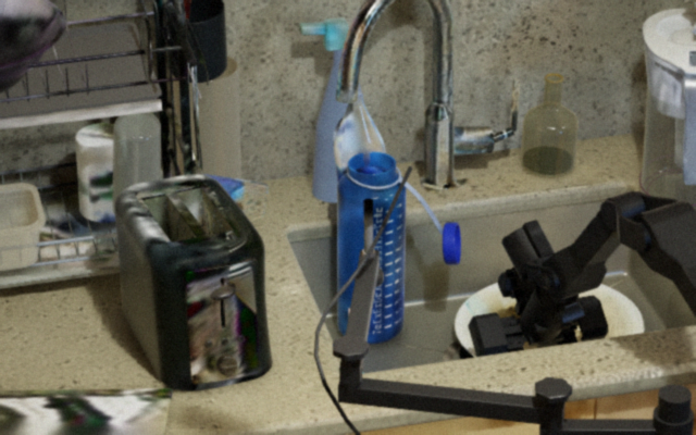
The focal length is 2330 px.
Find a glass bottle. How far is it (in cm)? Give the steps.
Position in the image: (541, 158)
Edges: (546, 177), (554, 73)
Apparent size = sqrt((554 - 546)**2 + (177 - 73)**2) = 104 px
True size ~ 15.4 cm
Depth = focal length * true size / apparent size = 2330 * 15.4 / 104 = 345.0 cm
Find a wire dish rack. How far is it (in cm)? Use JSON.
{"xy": [119, 81], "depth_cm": 310.8}
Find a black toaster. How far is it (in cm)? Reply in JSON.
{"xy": [193, 290], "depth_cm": 288.1}
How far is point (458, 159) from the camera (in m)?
3.487
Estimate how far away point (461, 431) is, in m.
2.992
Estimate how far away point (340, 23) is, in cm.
325.9
